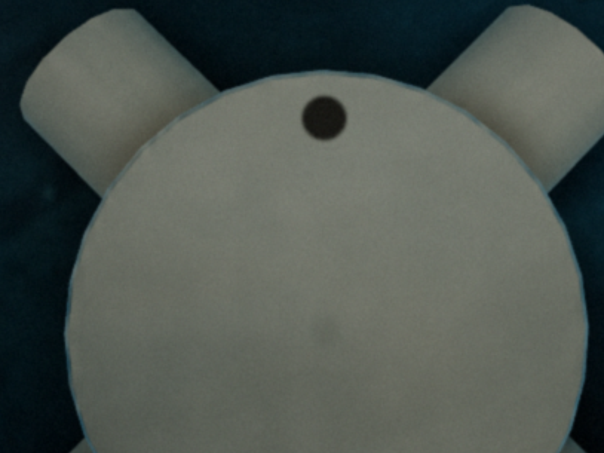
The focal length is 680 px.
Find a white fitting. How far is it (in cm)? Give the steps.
Location: (208, 318)
Edge pixels: (83, 237), (568, 237)
Span in pixels = 568 - 83 = 485 px
Actual span ≈ 6.1 cm
Distance from the camera = focal length * actual span / span in pixels = 680 * 6.1 / 485 = 8.6 cm
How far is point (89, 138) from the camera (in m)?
0.098
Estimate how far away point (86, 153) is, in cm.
9.9
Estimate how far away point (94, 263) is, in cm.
8.6
